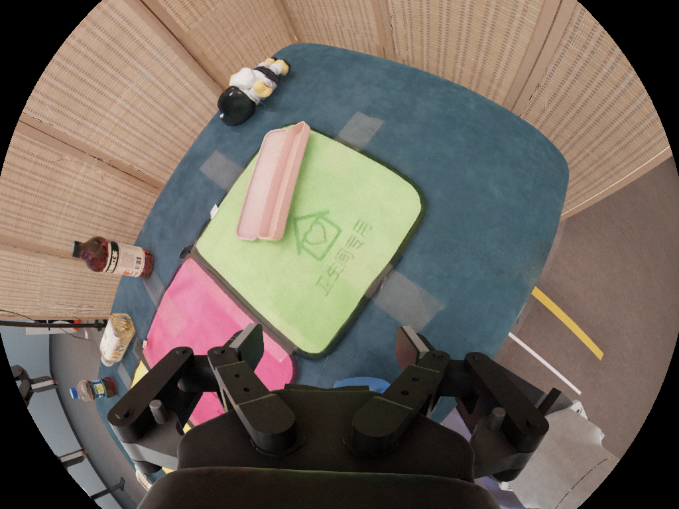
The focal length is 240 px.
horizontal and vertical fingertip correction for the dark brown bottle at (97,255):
420 millimetres to the left, then 39 millimetres up
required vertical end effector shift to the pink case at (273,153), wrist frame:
201 millimetres up
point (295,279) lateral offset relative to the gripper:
52 millimetres to the left
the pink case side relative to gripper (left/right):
Left
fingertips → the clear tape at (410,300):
183 millimetres
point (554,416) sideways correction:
321 millimetres to the right
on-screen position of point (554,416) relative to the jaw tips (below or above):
Below
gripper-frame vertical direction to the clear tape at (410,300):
Down
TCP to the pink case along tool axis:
245 millimetres
